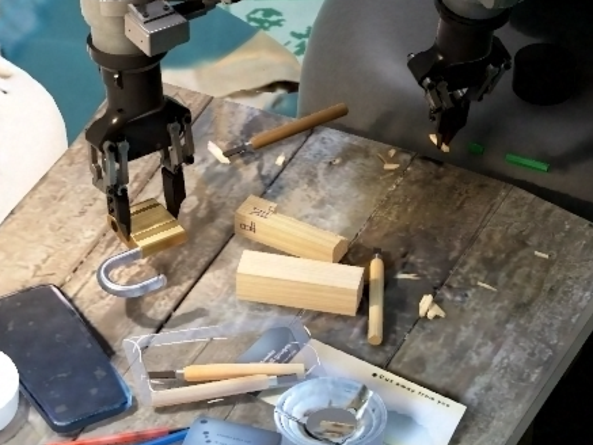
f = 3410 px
**Question:** how far away is the pale carved wood block located at column 293, row 238 from the camera in this shot
**Answer:** around 305 cm

**Question:** Depth to the spot at pixel column 117, row 190, please.
**Answer:** around 296 cm

**Question:** What's the front-to-back distance from the brass padlock located at column 158, row 234 to the spot at pixel column 50, row 101, relative to the camera?
**Answer:** around 56 cm

**Question:** The pale carved wood block located at column 293, row 238 to the dark smartphone located at column 56, row 390, how far?
**Answer:** around 28 cm

**Question:** Estimate the true distance between the brass padlock located at column 158, row 234 and the wooden handled chisel located at column 300, row 128.
**Answer:** around 25 cm

